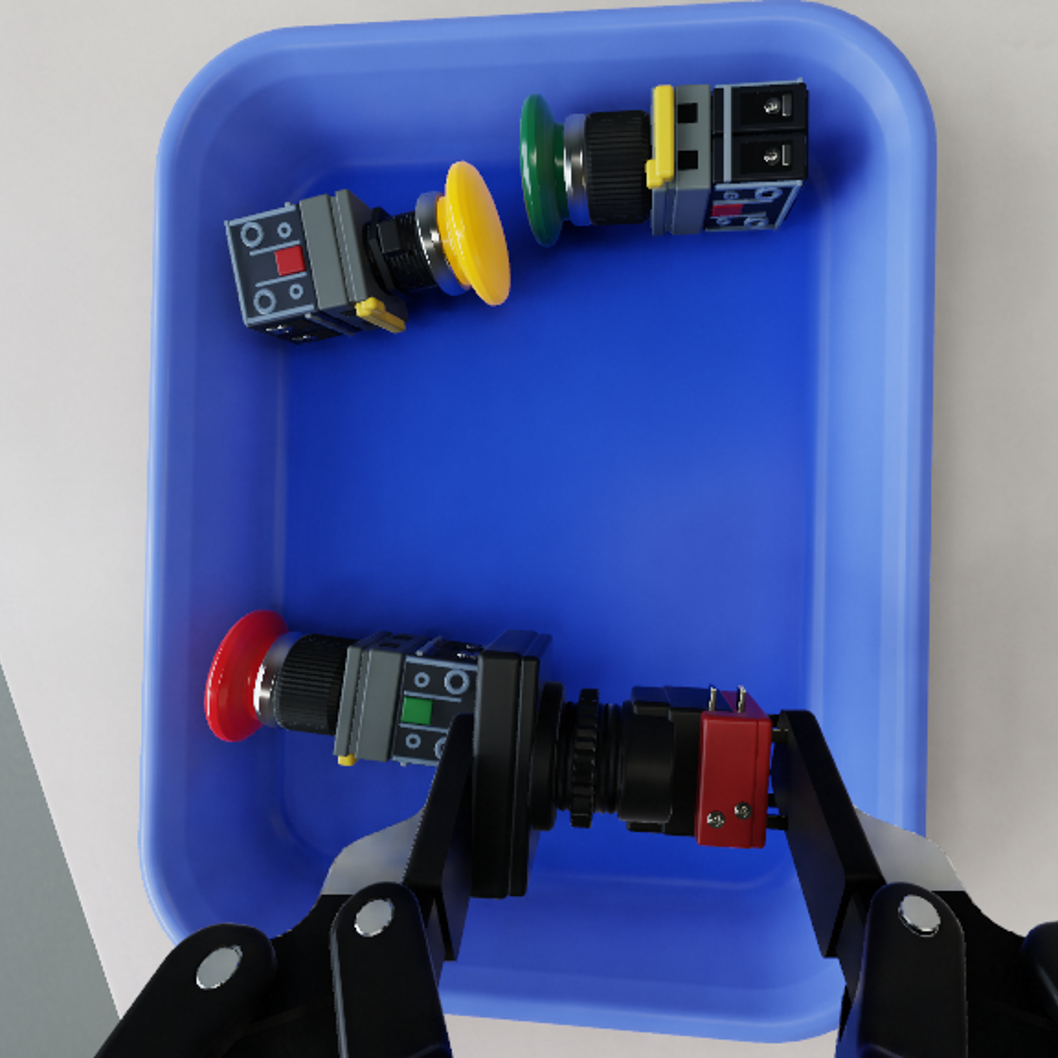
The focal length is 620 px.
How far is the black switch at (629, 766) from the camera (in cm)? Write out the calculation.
True span ≈ 5.6 cm
Endpoints: (472, 764), (769, 768)
Span in the image = √((769 − 472)² + (768 − 764)²) = 297 px
Depth = focal length × true span / span in the image = 620 × 5.6 / 297 = 11.7 cm
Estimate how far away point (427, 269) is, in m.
0.181
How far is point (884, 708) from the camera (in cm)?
16.6
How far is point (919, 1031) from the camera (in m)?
0.073
